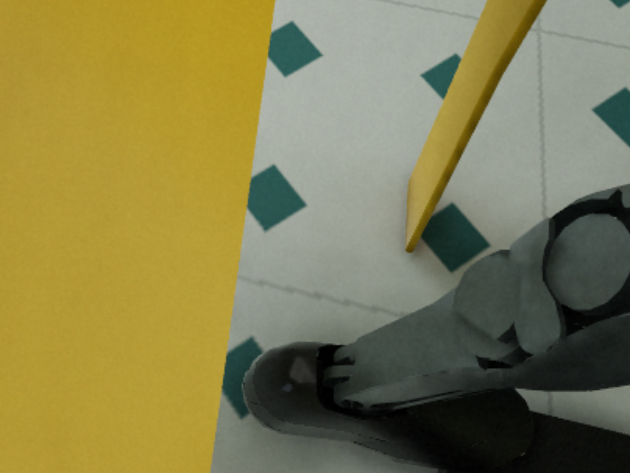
The photo places the surface at (97, 72) at a depth of 361 millimetres.
In camera coordinates, the surface at (467, 448) has a depth of 715 millimetres.
From the camera's viewpoint, the closer of the surface at (421, 347) and the surface at (25, 386) is the surface at (25, 386).
Between the surface at (552, 288) and the surface at (116, 147), the one lying at greater depth is the surface at (552, 288).
Relative to the camera, the surface at (74, 314) sits at a depth of 320 millimetres.
The vector from the surface at (467, 448) to the surface at (421, 347) has a length of 135 millimetres.
The segment joining the surface at (552, 288) and the surface at (97, 72) has a length of 271 millimetres.
